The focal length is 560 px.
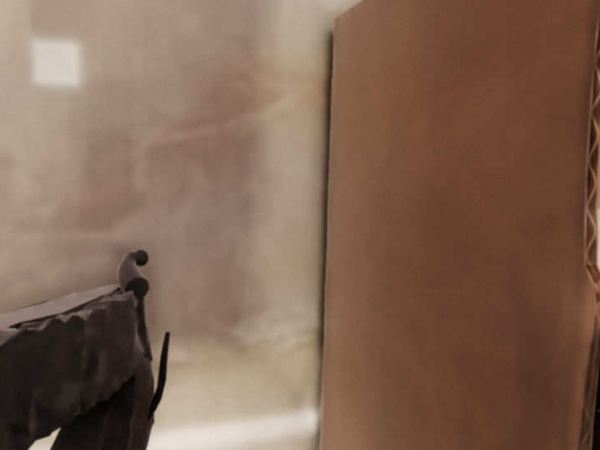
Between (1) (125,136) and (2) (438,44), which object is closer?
(2) (438,44)

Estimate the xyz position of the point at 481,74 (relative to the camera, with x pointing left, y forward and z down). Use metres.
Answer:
(-0.019, 0.058, -0.016)

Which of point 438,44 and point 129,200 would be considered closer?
point 438,44

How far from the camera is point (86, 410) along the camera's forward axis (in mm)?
51

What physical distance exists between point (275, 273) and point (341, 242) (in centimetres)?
1.5

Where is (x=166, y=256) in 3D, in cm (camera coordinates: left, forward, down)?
(2.3, 9.6, 0.5)

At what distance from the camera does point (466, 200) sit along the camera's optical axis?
6.1 centimetres

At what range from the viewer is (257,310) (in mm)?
102

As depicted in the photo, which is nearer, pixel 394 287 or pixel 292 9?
pixel 394 287

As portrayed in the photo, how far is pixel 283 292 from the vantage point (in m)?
0.103

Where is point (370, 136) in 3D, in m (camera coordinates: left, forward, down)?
(-0.011, 0.084, -0.013)

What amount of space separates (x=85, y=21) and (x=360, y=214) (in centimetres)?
5.3

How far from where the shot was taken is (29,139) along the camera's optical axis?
0.088m

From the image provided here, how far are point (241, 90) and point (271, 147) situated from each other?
11 millimetres

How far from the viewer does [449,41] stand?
64mm

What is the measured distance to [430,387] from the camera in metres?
0.067

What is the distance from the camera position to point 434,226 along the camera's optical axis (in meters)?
0.067

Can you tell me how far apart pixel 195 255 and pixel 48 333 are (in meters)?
0.054

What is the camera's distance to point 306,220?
10.4 cm

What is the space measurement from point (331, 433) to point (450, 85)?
63mm
